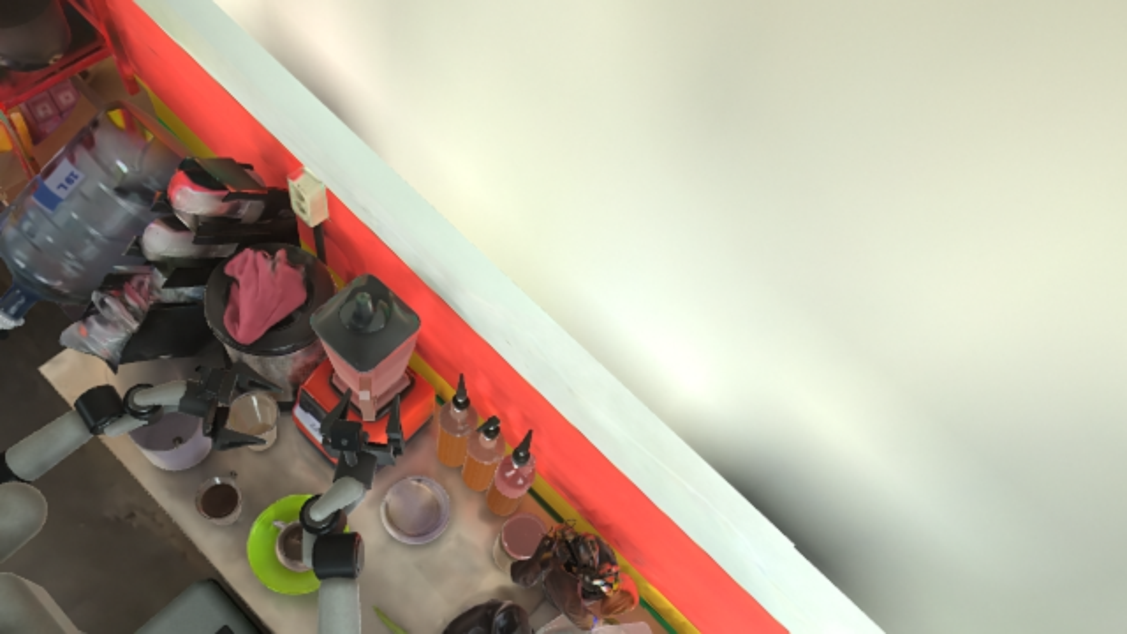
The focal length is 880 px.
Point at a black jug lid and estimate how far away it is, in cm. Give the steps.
Pixel: (374, 347)
Edges: (335, 352), (394, 293)
Size in the image = √((394 - 335)² + (352 - 293)²) = 83 px
Physical size ≈ 13.2 cm
Depth = focal length × physical size / size in the image = 880 × 13.2 / 83 = 140.0 cm
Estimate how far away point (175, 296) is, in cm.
163.9
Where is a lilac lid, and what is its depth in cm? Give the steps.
Pixel: (427, 515)
Edges: (380, 509), (450, 509)
Size in the image = 450 - 380 = 70 px
Physical size ≈ 13.1 cm
Depth = focal length × physical size / size in the image = 880 × 13.1 / 70 = 164.7 cm
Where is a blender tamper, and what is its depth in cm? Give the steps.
Pixel: (358, 309)
Edges: (341, 305), (387, 322)
Size in the image = √((387 - 341)² + (322 - 305)²) = 49 px
Physical size ≈ 7.5 cm
Depth = focal length × physical size / size in the image = 880 × 7.5 / 49 = 134.7 cm
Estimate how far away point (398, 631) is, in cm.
159.1
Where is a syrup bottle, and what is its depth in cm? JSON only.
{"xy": [451, 455], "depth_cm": 167.9}
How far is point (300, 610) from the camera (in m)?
1.585
